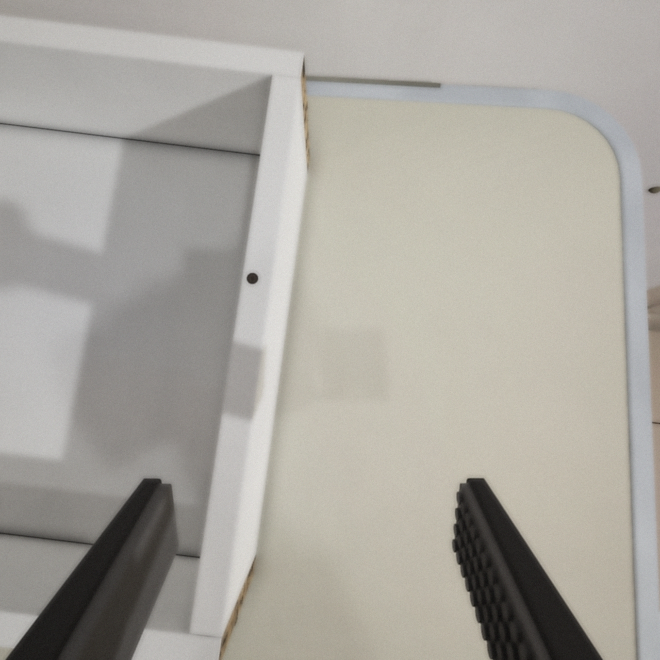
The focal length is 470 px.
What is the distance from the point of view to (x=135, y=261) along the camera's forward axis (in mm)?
234

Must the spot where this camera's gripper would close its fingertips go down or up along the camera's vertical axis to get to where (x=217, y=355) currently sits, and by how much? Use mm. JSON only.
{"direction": "up", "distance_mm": 32}

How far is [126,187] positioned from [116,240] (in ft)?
0.092

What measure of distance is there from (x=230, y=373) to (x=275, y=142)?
0.087m

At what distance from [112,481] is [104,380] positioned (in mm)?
48

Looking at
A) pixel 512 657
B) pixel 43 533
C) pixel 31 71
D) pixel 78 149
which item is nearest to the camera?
pixel 512 657

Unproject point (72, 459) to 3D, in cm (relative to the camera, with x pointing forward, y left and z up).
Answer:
(22.1, 12.2, -6.1)

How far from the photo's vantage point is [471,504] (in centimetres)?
10.9

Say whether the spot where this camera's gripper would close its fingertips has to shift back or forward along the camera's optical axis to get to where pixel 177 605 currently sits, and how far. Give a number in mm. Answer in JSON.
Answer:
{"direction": "forward", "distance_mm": 37}

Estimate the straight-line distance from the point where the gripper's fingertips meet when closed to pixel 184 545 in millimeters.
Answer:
120

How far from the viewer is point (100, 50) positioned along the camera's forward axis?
178 mm

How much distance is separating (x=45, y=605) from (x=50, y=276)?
0.147 meters

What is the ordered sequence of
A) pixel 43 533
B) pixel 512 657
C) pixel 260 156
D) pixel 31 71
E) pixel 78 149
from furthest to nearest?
pixel 78 149 → pixel 43 533 → pixel 31 71 → pixel 260 156 → pixel 512 657

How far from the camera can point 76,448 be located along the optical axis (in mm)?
222

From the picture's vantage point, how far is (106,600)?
0.084m

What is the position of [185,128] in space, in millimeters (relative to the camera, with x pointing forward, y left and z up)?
(225, 70, 97)

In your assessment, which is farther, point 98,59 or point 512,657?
point 98,59

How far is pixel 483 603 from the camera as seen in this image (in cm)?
9.8

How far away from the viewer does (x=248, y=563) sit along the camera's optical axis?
0.671 feet

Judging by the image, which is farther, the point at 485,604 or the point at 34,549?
the point at 34,549

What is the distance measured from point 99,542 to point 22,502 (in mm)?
160

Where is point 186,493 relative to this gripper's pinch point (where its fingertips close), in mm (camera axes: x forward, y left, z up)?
(88, 64, -32)

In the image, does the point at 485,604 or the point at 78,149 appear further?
the point at 78,149

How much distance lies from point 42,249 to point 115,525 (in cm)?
18.5

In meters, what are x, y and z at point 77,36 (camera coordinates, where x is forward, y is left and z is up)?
(0.179, 0.097, 0.113)

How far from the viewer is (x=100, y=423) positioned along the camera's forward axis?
0.224 m

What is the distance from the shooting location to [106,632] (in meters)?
0.084
